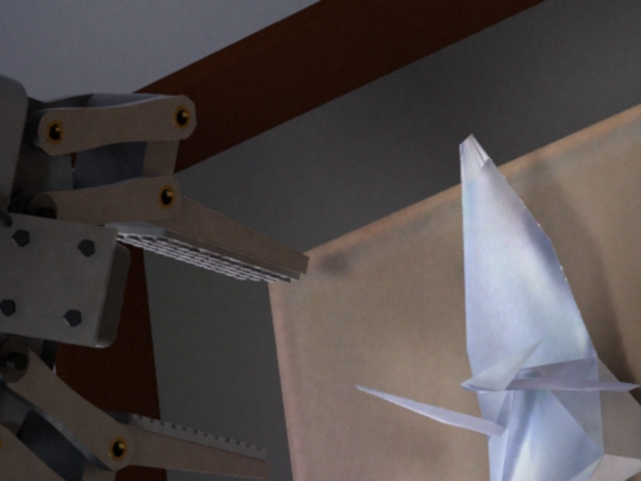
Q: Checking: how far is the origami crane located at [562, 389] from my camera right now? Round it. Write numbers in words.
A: Eighty-eight centimetres.
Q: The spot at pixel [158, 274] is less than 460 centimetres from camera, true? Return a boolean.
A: True
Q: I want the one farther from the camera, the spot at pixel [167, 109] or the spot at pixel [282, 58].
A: The spot at pixel [282, 58].
